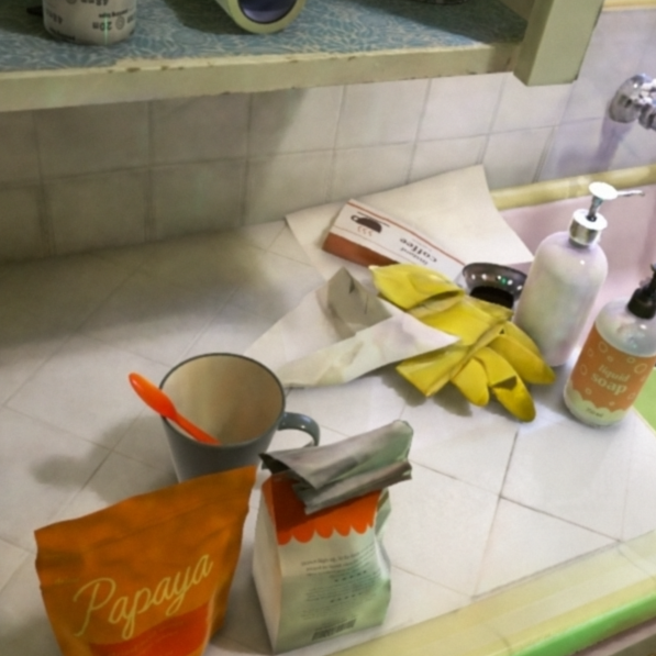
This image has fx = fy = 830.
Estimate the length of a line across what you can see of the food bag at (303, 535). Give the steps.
Real span ≈ 9.5 cm
Endpoints: (255, 533), (383, 540)
Span in the image = √((383 − 255)² + (540 − 533)²) = 128 px
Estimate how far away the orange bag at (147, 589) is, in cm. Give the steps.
Real span ≈ 12.3 cm
Endpoints: (50, 623), (238, 559)
Span in the image = √((238 − 50)² + (623 − 559)²) = 199 px
Depth = focal length × real span ÷ span in the image = 830 × 12.3 ÷ 199 = 51.3 cm
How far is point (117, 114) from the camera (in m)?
0.818
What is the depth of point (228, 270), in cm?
91.9
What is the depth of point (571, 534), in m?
0.724
